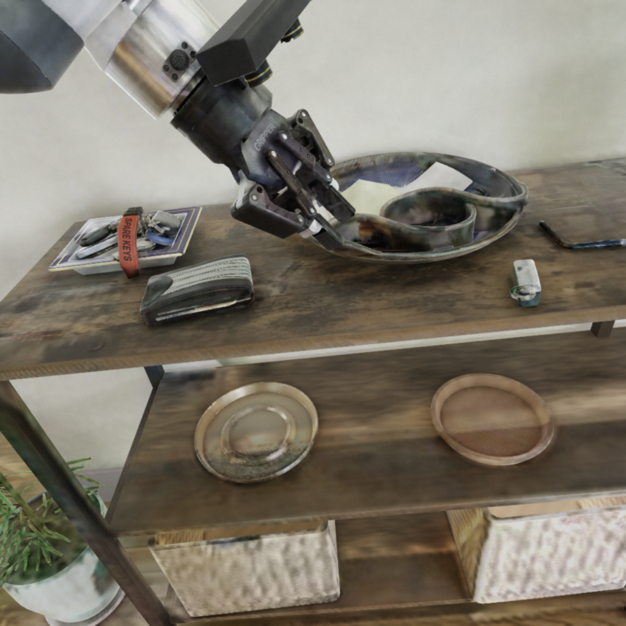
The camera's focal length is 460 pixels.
the point at column 214, row 303 z distance from camera = 18.5 in
farther item, the brown saucer at column 524, row 429 vs the hex key at column 573, row 246 = The brown saucer
deeper object, the small rectangular block at column 523, row 290 vs the metal dish at column 259, row 422 = The metal dish
farther target (the point at column 123, row 356, the point at column 139, row 134) = The point at column 139, row 134
lens-to-point at column 230, row 545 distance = 27.4 in
